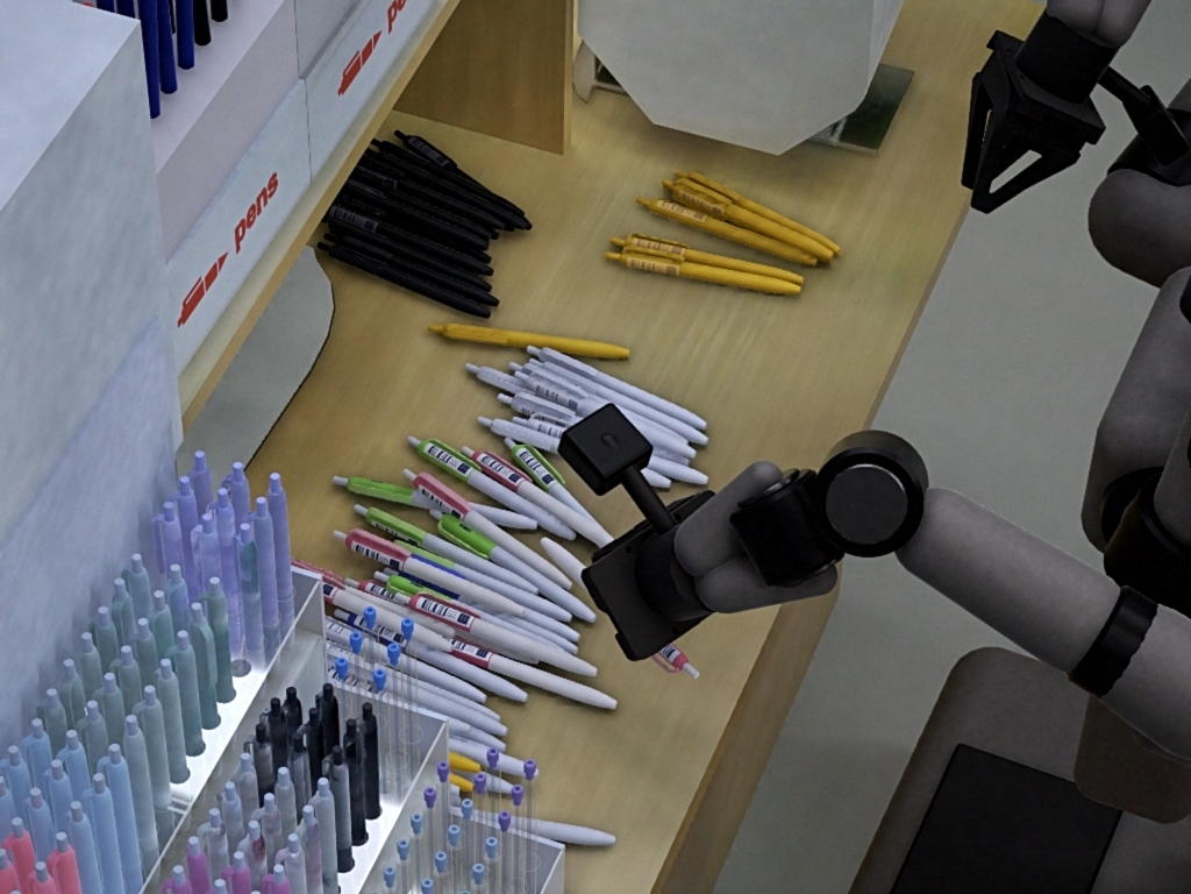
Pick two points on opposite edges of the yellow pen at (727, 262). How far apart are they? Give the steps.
Actual size ≈ 13.4 cm
Edge pixels: (625, 239), (803, 280)
Size in the image = sqrt((803 - 625)^2 + (280 - 239)^2) = 183 px
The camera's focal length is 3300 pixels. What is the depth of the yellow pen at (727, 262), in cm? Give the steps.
Distance = focal length * actual size / size in the image = 3300 * 13.4 / 183 = 241.6 cm
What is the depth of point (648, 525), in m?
1.996
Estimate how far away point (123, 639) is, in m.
1.773
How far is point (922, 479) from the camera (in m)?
1.869
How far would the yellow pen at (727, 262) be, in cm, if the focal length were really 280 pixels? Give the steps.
Distance = focal length * actual size / size in the image = 280 * 13.4 / 183 = 20.5 cm
